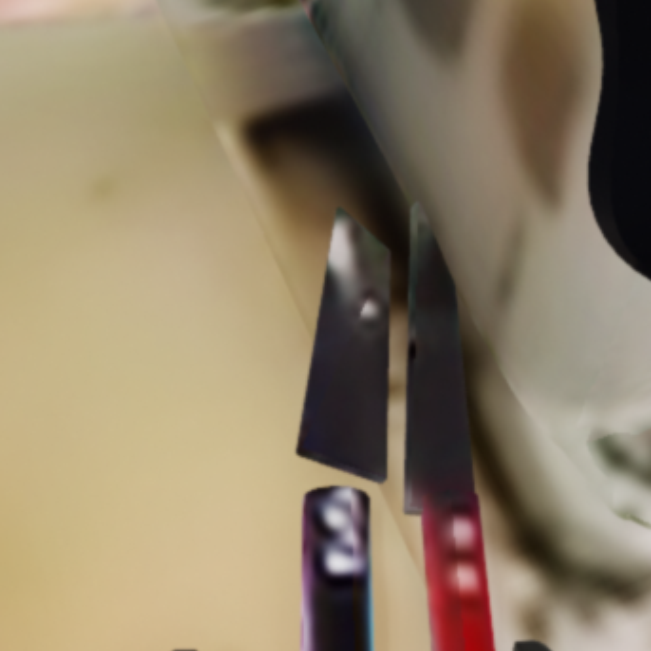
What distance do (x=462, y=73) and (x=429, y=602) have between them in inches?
2.49

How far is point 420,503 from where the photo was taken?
0.121 meters

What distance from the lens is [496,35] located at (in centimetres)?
10.4

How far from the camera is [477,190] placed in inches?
4.98

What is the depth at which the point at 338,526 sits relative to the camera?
11.6cm

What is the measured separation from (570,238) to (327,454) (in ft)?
0.134

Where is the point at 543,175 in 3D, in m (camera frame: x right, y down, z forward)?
(0.024, -0.016, 0.105)

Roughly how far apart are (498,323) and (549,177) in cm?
3.5

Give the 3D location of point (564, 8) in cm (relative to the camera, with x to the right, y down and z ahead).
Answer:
(2.2, -2.9, 8.8)

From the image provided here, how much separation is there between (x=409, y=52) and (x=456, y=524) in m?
0.063

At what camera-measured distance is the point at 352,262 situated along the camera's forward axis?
0.135 meters

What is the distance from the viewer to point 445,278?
135 mm

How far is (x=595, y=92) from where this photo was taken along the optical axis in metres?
0.089

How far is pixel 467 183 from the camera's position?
12.9 cm

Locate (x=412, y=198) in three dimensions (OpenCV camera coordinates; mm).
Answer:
(14, -20, 152)

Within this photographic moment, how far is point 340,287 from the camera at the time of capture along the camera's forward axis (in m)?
0.133
